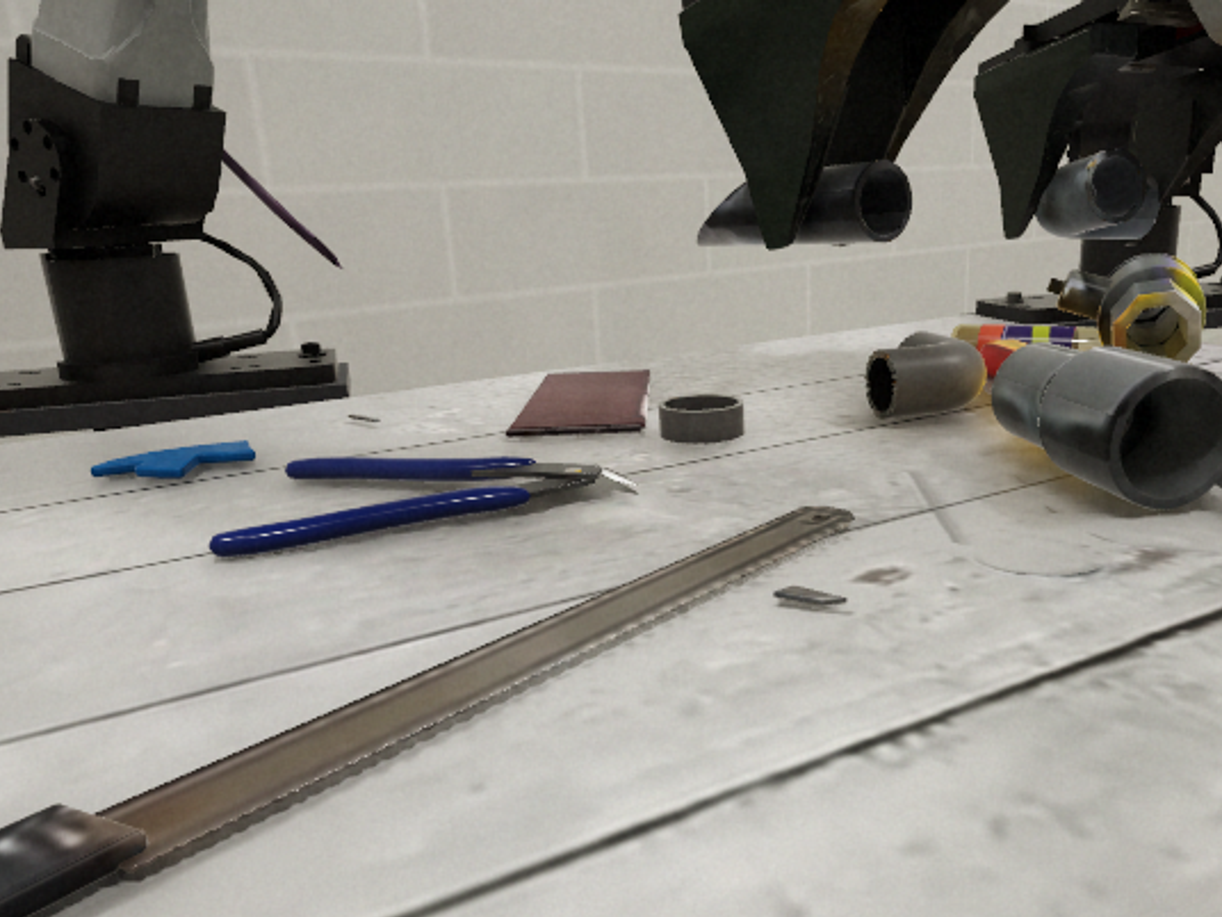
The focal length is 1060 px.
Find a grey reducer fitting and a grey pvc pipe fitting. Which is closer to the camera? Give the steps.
Grey reducer fitting: pixel (1095, 429), depth ≈ 29.8 cm
Grey pvc pipe fitting: pixel (890, 388), depth ≈ 44.2 cm
Compare the depths: 29.8 < 44.2
Closer: grey reducer fitting
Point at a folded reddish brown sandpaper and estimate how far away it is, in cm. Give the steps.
Location: (546, 407)
Edges: (524, 405), (647, 400)
Size in the image = √((647 − 524)² + (405 − 400)²) = 123 px
Physical size ≈ 5.3 cm
Depth = focal length × physical size ÷ size in the image = 1060 × 5.3 ÷ 123 = 45.7 cm
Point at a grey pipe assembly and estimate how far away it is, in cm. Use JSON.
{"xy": [1159, 272], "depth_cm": 41.5}
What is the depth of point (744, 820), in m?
0.167
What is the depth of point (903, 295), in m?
1.361
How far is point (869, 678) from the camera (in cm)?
21.2
